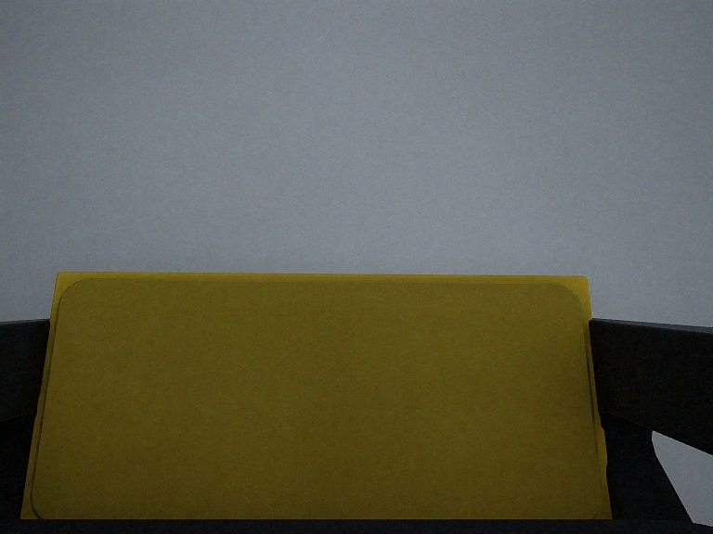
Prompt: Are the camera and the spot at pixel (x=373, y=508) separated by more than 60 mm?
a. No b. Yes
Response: b

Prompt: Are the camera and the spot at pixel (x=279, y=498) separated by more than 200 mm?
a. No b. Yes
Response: a

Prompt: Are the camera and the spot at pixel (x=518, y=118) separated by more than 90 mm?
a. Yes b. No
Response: a

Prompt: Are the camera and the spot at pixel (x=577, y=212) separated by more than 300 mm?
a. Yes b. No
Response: b

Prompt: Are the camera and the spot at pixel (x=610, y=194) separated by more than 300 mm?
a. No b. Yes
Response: a

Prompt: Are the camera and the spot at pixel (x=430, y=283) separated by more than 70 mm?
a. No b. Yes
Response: b

